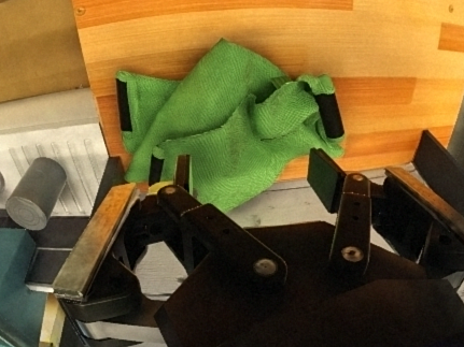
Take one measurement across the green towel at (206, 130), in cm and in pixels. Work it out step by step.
Physical size ≈ 17.6 cm
Edges: (132, 154), (334, 89)
Apparent size = √((334 − 132)² + (154 − 89)²) = 212 px
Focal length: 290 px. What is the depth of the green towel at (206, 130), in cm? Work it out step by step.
Distance = focal length × physical size ÷ apparent size = 290 × 17.6 ÷ 212 = 24.1 cm
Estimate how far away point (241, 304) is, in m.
0.07
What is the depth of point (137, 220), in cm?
11.1
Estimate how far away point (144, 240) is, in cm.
11.6
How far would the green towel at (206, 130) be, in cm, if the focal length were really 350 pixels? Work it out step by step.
Distance = focal length × physical size ÷ apparent size = 350 × 17.6 ÷ 212 = 29.1 cm
